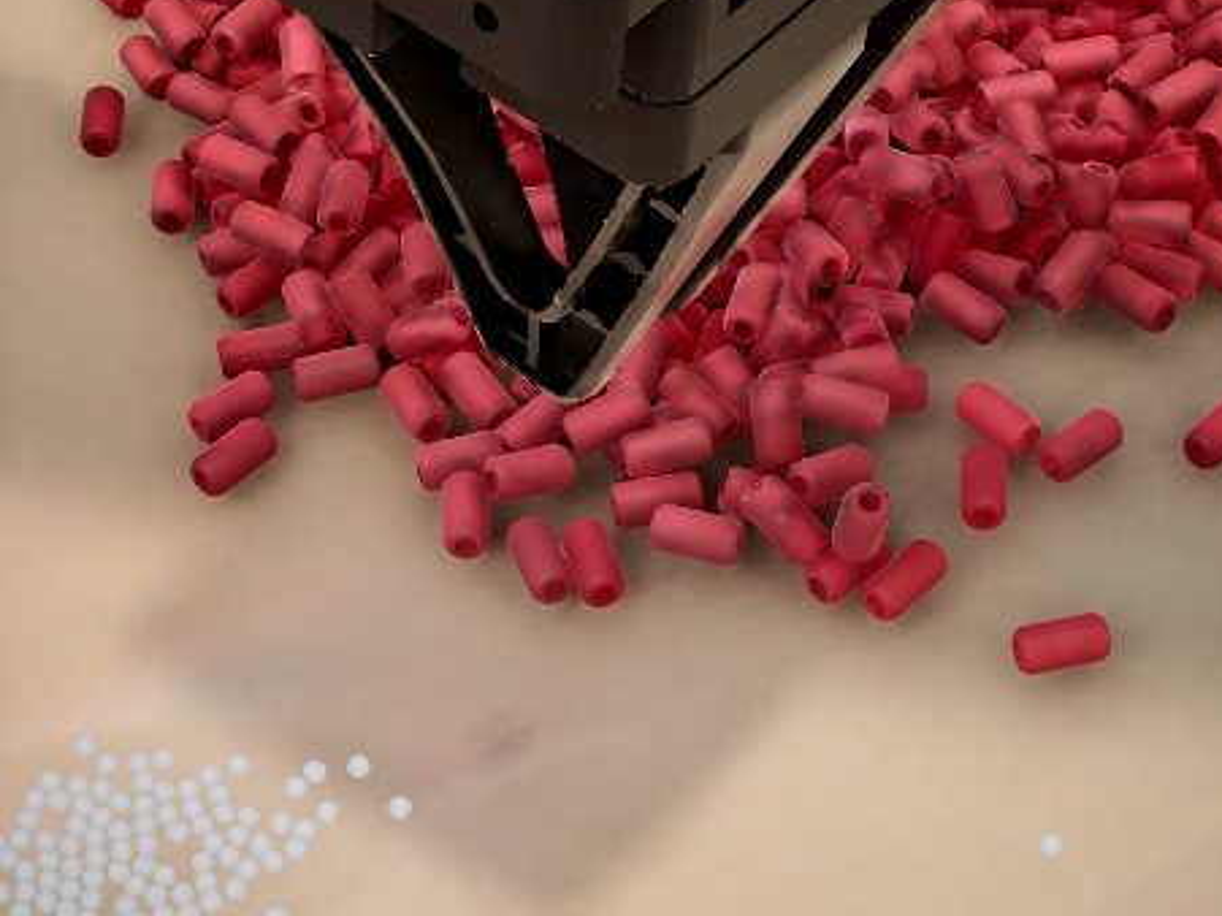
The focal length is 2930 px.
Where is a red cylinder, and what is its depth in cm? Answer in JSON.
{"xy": [334, 215], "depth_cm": 37.6}
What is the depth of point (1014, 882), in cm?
31.3
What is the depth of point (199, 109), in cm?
40.6
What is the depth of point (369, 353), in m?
0.367
